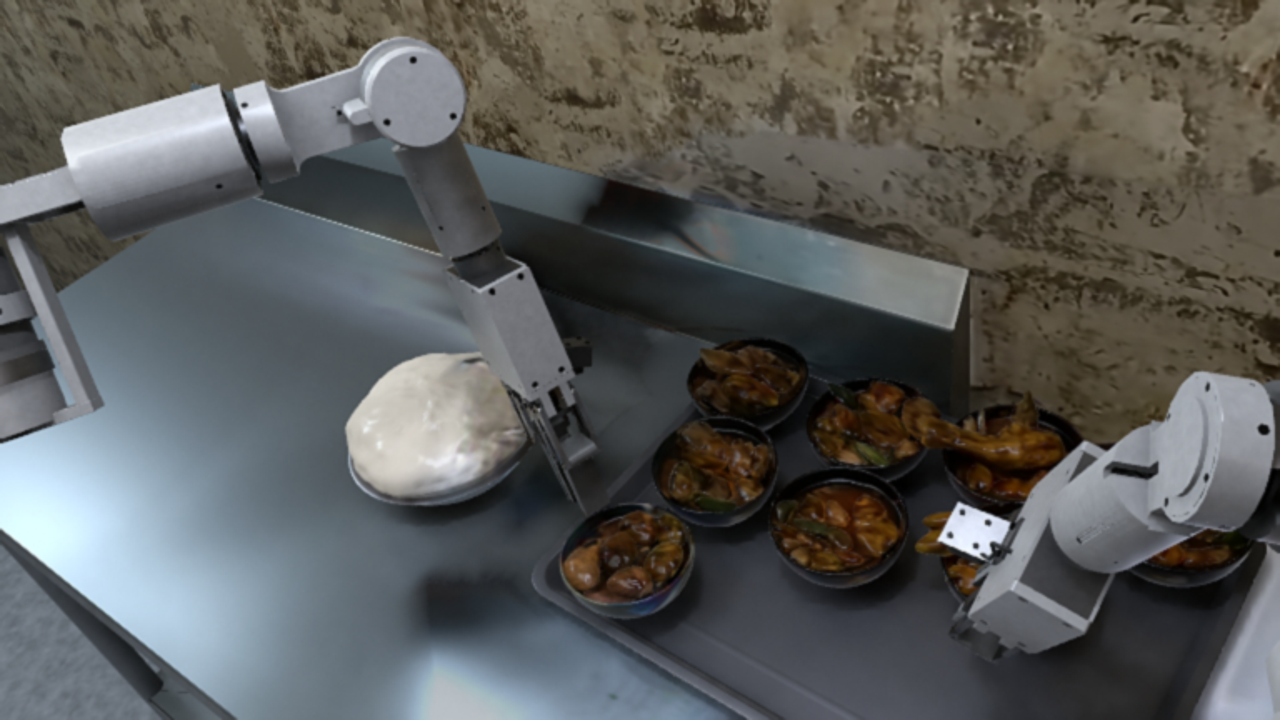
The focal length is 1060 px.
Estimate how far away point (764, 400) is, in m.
0.938
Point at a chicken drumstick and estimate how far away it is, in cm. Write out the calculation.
Location: (1012, 437)
Edges: (921, 438), (1064, 448)
Span in pixels = sqrt((1064 - 921)^2 + (448 - 438)^2) = 143 px
True span: about 10.8 cm
Depth = focal length * true span / span in pixels = 1060 * 10.8 / 143 = 80.1 cm
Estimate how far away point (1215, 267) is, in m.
0.752
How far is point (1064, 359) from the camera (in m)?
0.886
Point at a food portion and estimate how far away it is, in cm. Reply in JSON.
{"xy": [889, 434], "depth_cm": 88.3}
